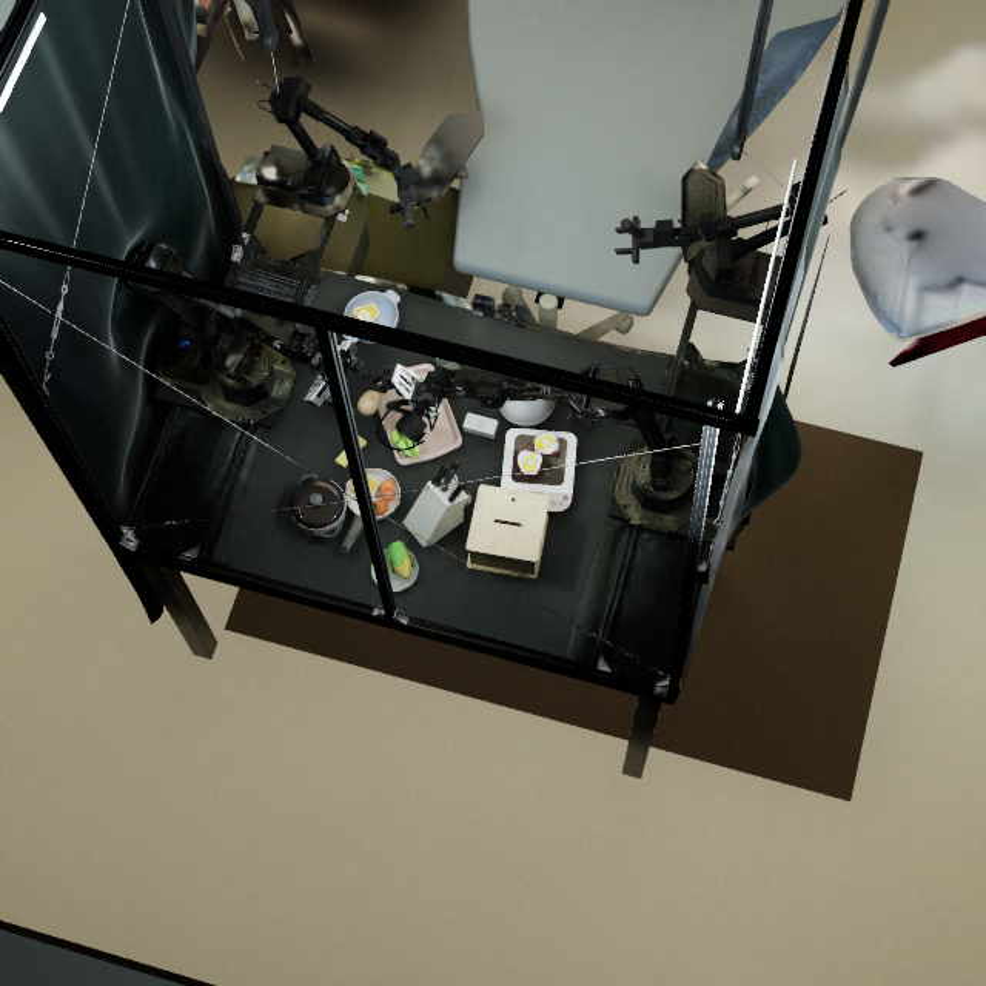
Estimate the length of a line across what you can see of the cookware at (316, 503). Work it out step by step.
Real size: about 11.3 cm
Opposite edges: (298, 485), (335, 522)
Size in pixels = sqrt((335 - 298)^2 + (522 - 485)^2) = 52 px
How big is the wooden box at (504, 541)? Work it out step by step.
Real size: about 18.3 cm
Opposite edges: (499, 574), (514, 490)
Size in pixels = sqrt((514 - 499)^2 + (574 - 490)^2) = 85 px
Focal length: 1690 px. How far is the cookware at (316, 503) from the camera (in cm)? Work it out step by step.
Distance = focal length * real size / size in pixels = 1690 * 11.3 / 52 = 367.2 cm
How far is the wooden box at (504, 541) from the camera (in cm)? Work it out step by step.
Distance = focal length * real size / size in pixels = 1690 * 18.3 / 85 = 363.8 cm
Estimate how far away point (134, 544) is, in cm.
356.4
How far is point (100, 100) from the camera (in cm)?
296.0
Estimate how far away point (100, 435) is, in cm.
332.3
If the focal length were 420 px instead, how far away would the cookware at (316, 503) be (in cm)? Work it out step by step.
Distance = focal length * real size / size in pixels = 420 * 11.3 / 52 = 91.3 cm
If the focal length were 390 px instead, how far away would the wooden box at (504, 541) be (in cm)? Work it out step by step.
Distance = focal length * real size / size in pixels = 390 * 18.3 / 85 = 84.0 cm
